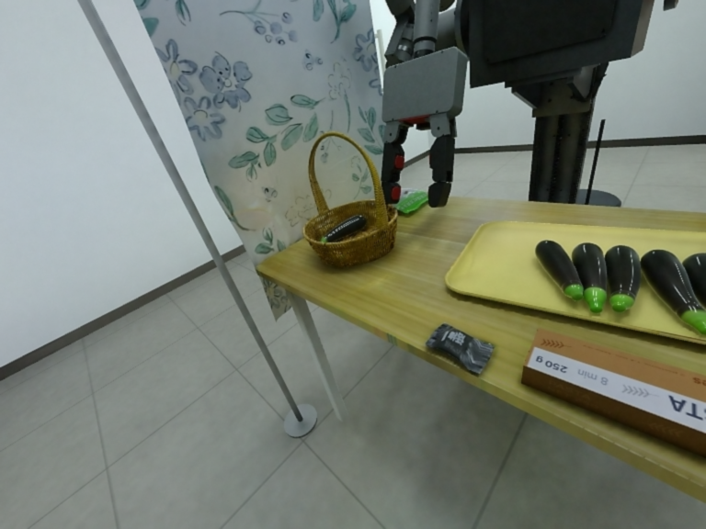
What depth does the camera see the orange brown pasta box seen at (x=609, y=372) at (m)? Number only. 0.324
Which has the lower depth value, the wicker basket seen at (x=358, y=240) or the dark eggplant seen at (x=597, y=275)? dark eggplant
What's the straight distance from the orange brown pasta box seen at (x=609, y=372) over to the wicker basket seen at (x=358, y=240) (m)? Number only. 0.461
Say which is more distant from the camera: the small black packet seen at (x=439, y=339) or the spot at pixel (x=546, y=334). small black packet seen at (x=439, y=339)
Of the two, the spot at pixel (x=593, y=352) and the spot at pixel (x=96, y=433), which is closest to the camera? spot at pixel (x=593, y=352)
